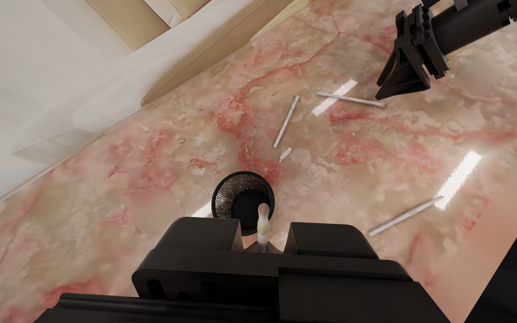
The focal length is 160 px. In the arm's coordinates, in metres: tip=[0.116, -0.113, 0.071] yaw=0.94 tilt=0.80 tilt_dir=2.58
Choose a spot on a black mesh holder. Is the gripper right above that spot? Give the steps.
Black mesh holder: at (246, 200)
Spot straight below the gripper: (267, 237)
Offset right in the image ≈ -0.044 m
Offset up in the image ≈ 0.063 m
Image right, in the arm's axes = (cos(yaw), sin(yaw)) = (cos(0.94), sin(0.94)) = (0.590, 0.808)
Image up, in the arm's axes = (-sin(yaw), cos(yaw)) = (-0.808, 0.590)
Move = offset right · image right + offset up · image up = -0.044 · (0.590, 0.808) + 0.063 · (-0.808, 0.590) = (-0.077, 0.002) m
Target = tip + move = (0.116, -0.113) + (-0.077, 0.002) = (0.039, -0.111) m
Distance to move = √((-0.077)² + 0.002²) = 0.077 m
Lined up (within 0.02 m)? 0.077 ≥ 0.02, so no
